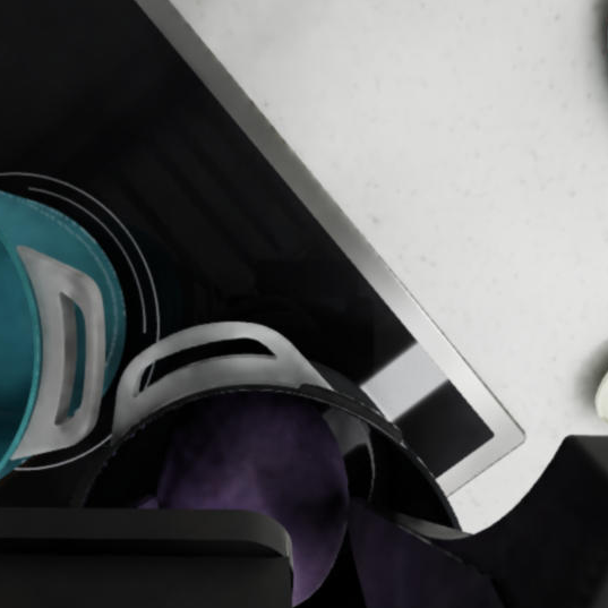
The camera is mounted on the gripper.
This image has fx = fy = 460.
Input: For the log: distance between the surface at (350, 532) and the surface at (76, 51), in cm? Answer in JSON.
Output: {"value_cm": 22.8}
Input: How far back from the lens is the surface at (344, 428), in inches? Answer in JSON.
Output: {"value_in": 8.1}
